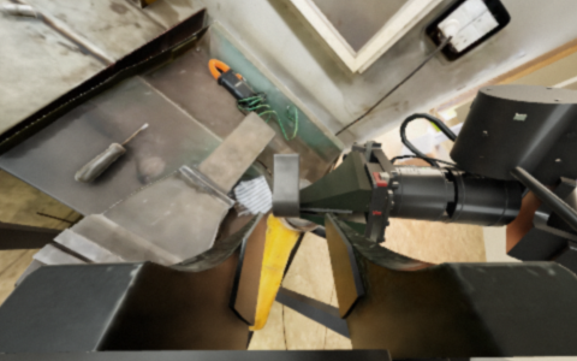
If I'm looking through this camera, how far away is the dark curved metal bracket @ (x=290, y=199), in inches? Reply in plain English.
From where the picture was taken, the dark curved metal bracket @ (x=290, y=199) is about 6.1 in away.

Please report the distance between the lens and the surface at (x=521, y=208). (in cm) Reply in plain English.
Measured from the camera, the surface at (x=521, y=208) is 17.0 cm away.

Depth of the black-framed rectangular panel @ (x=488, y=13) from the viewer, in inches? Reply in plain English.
Looking through the camera, the black-framed rectangular panel @ (x=488, y=13) is about 14.9 in away.

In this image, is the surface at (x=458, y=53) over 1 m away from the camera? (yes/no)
No

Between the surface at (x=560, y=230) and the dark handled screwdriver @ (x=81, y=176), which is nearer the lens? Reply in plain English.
Weighing the dark handled screwdriver @ (x=81, y=176) against the surface at (x=560, y=230) for camera distance, the nearer is the surface at (x=560, y=230).

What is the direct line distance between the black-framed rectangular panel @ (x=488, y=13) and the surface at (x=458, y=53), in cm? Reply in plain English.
Measured point to point, the black-framed rectangular panel @ (x=488, y=13) and the surface at (x=458, y=53) are 7.7 cm apart.

